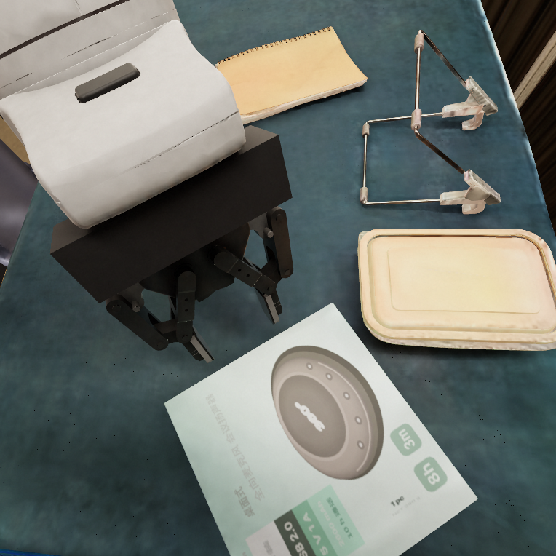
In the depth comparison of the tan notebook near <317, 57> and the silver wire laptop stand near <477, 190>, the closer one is the silver wire laptop stand.
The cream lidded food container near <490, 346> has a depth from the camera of 11.0 inches.
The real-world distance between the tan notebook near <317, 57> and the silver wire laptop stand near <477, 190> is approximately 13.7 inches.
